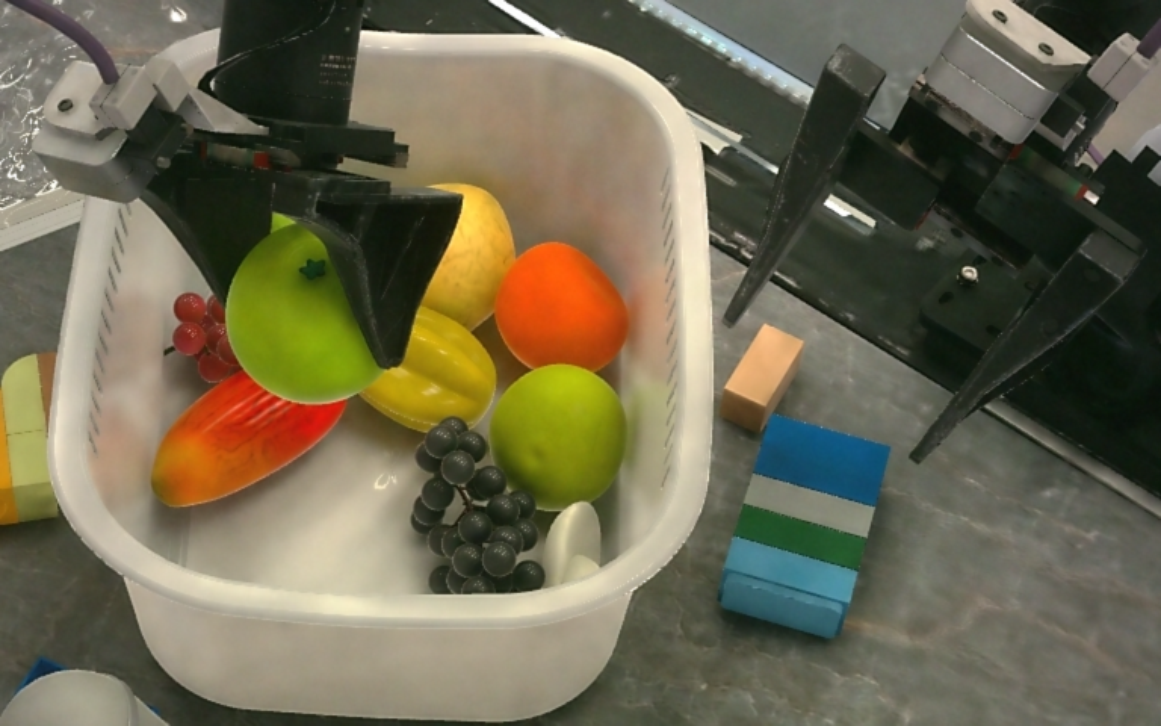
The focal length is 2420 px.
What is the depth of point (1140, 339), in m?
1.18
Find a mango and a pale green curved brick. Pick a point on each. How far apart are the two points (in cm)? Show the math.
Mango: pixel (191, 465), depth ≈ 117.9 cm
Pale green curved brick: pixel (30, 457), depth ≈ 119.1 cm
Gap in the image plane ≈ 8.1 cm
Depth gap = 119.1 − 117.9 = 1.2 cm
Distance = √(gap in the image plane² + depth gap²) = √(8.1² + 1.2²) = 8.2 cm
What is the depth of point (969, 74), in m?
0.83
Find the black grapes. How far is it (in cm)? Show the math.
Pixel: (439, 446)
Edges: (411, 514), (534, 498)
Apparent size = √((534 − 411)² + (514 − 498)²) = 124 px
True size ≈ 6.1 cm
Depth = focal length × true size / apparent size = 2420 × 6.1 / 124 = 119.0 cm
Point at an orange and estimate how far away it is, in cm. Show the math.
Pixel: (582, 327)
Edges: (511, 265), (608, 362)
Apparent size = √((608 − 511)² + (362 − 265)²) = 137 px
True size ≈ 7.1 cm
Depth = focal length × true size / apparent size = 2420 × 7.1 / 137 = 125.4 cm
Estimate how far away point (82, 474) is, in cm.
104.5
